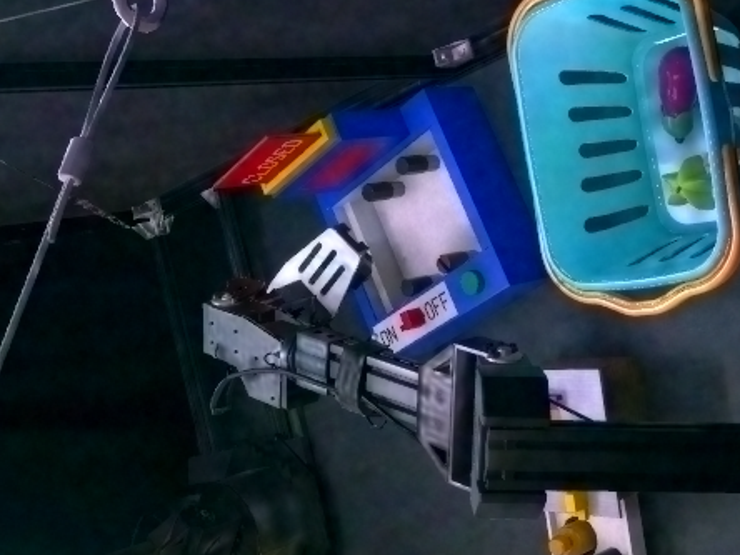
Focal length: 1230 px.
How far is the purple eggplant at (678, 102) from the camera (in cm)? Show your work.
Physical span ≈ 7.9 cm
Edge pixels: (673, 48), (683, 139)
Apparent span = √((683 − 673)² + (139 − 48)²) = 92 px
Depth = focal length × physical span / apparent span = 1230 × 7.9 / 92 = 105.6 cm
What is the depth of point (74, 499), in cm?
156.3
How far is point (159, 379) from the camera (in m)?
1.655
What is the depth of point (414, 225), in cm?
131.4
